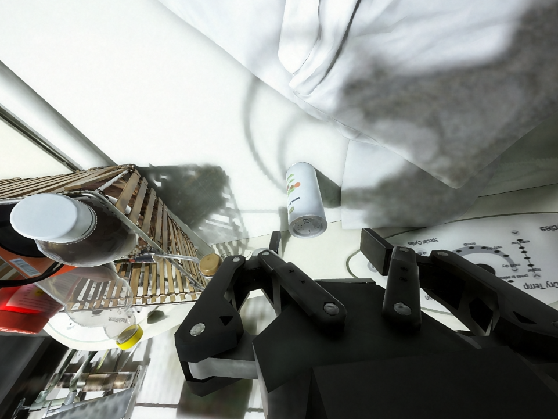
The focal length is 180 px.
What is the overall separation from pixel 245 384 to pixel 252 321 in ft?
0.511

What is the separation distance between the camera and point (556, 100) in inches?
3.95

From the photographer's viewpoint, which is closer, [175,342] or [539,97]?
[175,342]

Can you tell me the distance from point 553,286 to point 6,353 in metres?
1.344

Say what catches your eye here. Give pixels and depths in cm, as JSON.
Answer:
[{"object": "wooden slat basket", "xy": [81, 184], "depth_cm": 13.4}]

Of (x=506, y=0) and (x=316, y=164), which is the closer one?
(x=506, y=0)

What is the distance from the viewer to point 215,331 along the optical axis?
0.064 m

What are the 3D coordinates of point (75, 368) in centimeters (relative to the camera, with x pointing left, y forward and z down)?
(80.6, 70.0, 63.2)

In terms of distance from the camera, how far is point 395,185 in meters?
0.236

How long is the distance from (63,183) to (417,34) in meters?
0.280

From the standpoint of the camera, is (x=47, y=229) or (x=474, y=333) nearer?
(x=474, y=333)

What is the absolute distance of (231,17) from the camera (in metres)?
0.123

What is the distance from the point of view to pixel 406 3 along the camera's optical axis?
0.280 ft

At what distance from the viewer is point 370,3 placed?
86 millimetres

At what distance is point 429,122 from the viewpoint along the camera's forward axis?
0.128 meters

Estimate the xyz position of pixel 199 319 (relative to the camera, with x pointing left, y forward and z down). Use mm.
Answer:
(31, 69, 43)

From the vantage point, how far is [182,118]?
0.617 ft
